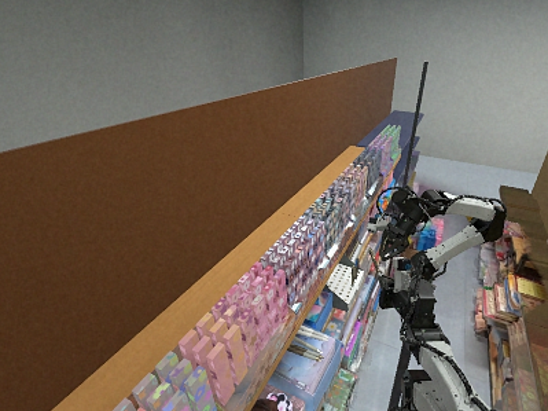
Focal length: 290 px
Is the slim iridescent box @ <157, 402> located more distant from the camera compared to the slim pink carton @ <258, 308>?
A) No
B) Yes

A)

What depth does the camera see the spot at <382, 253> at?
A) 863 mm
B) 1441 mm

A)

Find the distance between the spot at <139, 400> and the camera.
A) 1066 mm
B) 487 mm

B)

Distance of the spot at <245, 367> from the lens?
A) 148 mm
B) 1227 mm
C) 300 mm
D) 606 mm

D)

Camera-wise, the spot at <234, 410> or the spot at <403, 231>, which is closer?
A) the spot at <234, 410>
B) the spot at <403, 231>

A)

